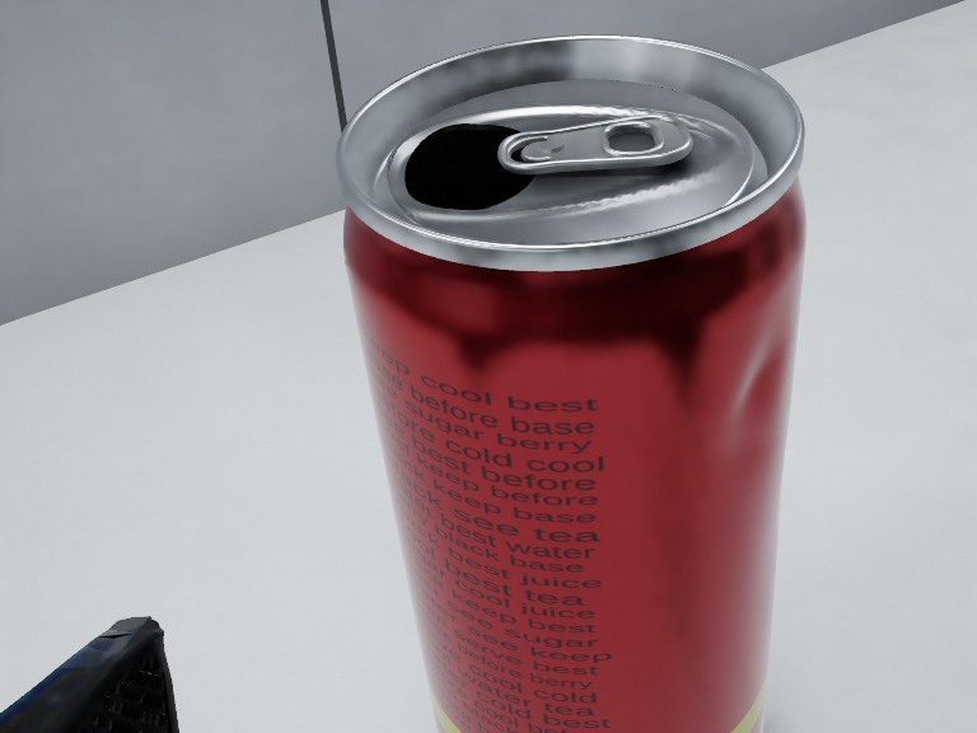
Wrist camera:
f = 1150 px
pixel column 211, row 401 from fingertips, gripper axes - 0.096 meters to the left, 0.054 meters down, 0.207 meters forward
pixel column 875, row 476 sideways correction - 0.084 meters to the right
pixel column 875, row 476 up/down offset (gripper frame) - 0.053 meters down
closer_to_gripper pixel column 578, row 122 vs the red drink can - the red drink can
